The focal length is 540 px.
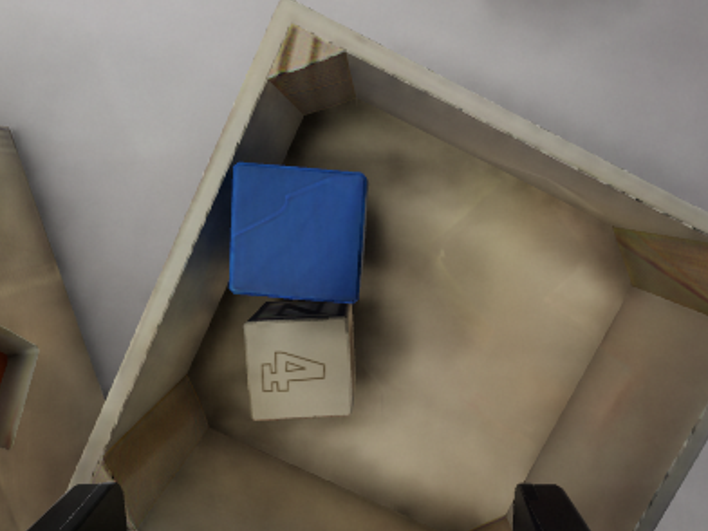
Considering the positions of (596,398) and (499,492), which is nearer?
(596,398)

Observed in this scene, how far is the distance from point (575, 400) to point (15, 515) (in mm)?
165

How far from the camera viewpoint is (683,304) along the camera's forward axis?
0.476ft

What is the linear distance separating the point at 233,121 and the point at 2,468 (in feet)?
0.347

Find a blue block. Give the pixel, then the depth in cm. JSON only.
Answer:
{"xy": [280, 255], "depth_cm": 11.9}

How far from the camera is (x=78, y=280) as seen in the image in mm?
186

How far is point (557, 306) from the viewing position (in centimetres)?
17.7

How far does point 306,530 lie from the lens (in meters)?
0.159

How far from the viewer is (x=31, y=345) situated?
6.41 inches

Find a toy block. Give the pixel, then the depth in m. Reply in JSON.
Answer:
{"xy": [289, 376], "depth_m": 0.154}

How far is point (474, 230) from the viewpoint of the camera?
0.574 ft

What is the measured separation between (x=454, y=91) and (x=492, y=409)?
114 millimetres

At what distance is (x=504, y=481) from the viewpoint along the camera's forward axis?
18.6 cm

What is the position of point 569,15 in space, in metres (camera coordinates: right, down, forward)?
(0.069, -0.080, 0.169)

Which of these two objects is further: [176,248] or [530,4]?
[530,4]

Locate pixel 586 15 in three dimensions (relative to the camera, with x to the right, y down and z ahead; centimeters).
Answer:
(7.4, -8.0, 16.9)

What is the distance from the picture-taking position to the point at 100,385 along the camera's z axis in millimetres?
191

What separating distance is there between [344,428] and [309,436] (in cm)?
1.2

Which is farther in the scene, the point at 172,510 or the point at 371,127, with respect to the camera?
the point at 371,127
